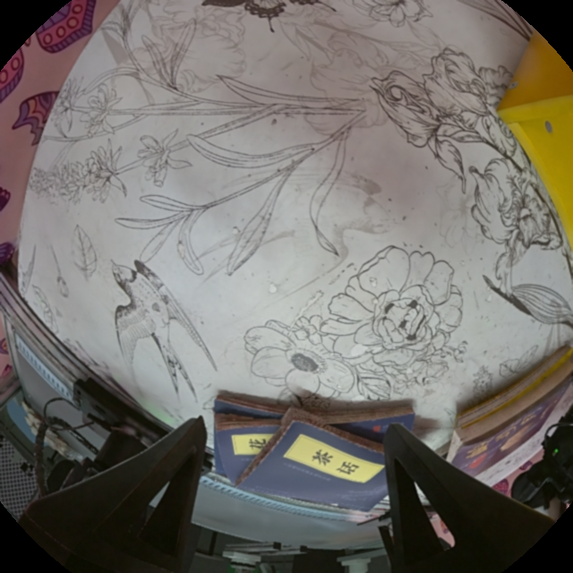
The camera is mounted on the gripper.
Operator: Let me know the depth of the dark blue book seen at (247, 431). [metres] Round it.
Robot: Looks like 0.19 m.
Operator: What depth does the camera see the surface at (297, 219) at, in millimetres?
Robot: Around 143 mm.
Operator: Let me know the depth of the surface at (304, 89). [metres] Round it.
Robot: Around 0.11 m.
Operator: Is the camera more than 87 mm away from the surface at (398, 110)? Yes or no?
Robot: yes
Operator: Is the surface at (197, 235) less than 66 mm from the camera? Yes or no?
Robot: no
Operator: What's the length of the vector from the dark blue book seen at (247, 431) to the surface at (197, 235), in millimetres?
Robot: Close to 166 mm.
